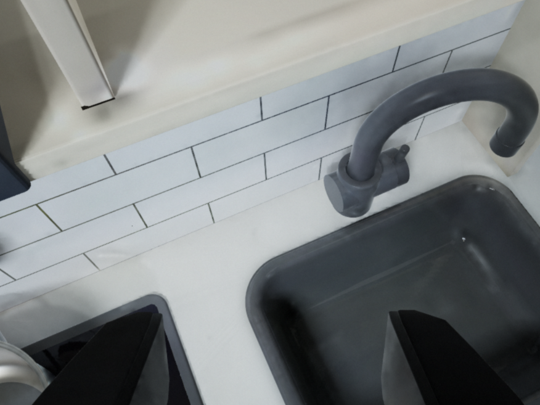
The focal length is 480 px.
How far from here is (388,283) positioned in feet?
1.42

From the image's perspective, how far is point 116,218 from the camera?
0.33 metres

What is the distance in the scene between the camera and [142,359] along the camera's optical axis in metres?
0.09

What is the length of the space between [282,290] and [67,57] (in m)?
0.31

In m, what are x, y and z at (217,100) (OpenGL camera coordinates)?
(-0.014, 0.027, -0.126)

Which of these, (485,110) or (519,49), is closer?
(519,49)

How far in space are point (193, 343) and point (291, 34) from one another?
27.5 cm

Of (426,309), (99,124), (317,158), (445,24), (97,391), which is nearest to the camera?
(97,391)

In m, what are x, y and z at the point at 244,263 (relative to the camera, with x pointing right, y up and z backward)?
(-0.020, -0.049, -0.382)

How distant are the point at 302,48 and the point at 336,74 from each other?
0.18m

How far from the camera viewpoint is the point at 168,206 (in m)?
0.35

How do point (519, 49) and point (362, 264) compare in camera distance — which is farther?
point (362, 264)

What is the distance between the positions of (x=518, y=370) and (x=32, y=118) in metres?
0.40

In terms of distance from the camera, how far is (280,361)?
34.0 cm

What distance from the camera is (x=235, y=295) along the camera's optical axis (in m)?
0.37

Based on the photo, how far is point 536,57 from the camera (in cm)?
33.4

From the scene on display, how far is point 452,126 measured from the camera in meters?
0.44
